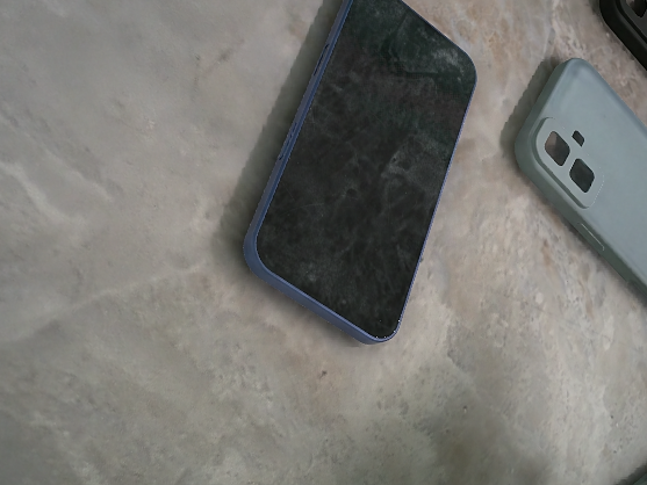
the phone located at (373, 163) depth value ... 43.4 centimeters
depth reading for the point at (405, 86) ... 45.5 centimeters
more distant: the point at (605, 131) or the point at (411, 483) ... the point at (605, 131)
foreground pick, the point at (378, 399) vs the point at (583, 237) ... the point at (378, 399)
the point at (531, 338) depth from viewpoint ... 47.5 centimeters
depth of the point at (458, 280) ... 45.9 centimeters
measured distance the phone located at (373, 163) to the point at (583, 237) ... 12.9 centimeters
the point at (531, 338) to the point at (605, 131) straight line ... 11.3 centimeters
